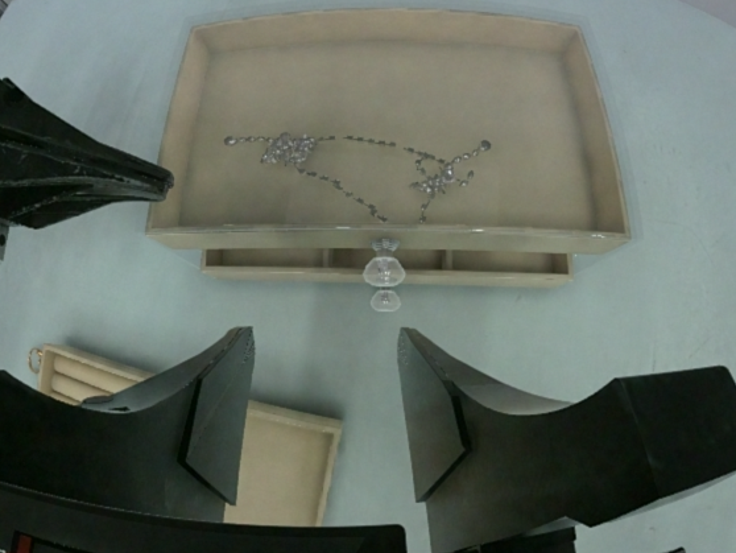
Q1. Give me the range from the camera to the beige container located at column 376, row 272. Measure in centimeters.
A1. 18 centimeters.

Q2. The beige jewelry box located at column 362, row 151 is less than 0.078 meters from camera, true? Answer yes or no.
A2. No

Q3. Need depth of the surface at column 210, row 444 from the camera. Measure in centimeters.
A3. Close to 9 centimeters.

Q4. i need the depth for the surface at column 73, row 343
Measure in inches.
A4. I'd estimate 11 inches.

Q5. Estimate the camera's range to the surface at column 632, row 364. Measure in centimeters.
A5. The depth is 25 centimeters.

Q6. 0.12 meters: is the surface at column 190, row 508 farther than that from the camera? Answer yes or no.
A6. No

